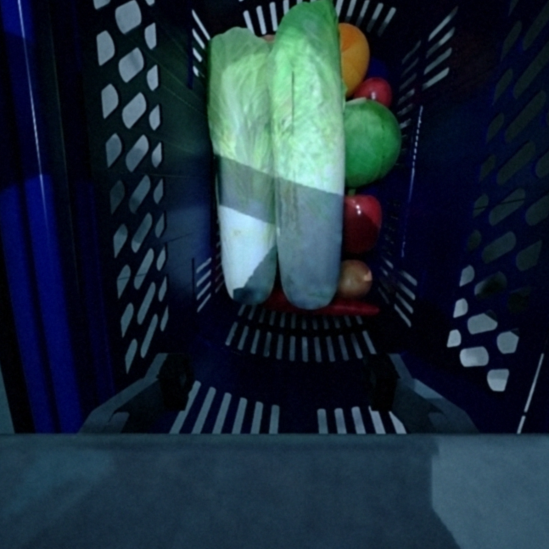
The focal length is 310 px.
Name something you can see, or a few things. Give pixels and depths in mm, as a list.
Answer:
- white green napa cabbage [245,141]: 310 mm
- blue basket [52,351]: 169 mm

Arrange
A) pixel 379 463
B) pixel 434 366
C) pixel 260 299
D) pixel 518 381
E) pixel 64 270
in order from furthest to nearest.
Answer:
1. pixel 260 299
2. pixel 434 366
3. pixel 518 381
4. pixel 64 270
5. pixel 379 463

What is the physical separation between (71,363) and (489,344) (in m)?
0.260

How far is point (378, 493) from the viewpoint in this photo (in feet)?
0.259

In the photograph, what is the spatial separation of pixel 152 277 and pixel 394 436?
0.666 feet

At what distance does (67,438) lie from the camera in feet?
0.305

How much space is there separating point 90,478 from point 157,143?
21.5cm

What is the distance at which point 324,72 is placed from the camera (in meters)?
0.278

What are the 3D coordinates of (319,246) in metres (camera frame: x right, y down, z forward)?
(0.047, -0.031, 0.316)

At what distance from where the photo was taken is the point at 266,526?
0.073m

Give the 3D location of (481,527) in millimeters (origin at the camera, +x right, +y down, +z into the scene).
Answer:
(46, 56, 73)

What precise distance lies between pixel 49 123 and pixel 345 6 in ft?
1.094

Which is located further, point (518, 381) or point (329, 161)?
point (329, 161)

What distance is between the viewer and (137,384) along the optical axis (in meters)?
0.122

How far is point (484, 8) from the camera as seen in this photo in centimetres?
21.2

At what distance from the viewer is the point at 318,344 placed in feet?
1.766

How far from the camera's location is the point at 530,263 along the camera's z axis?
0.472 meters

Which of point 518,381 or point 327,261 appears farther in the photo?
point 327,261
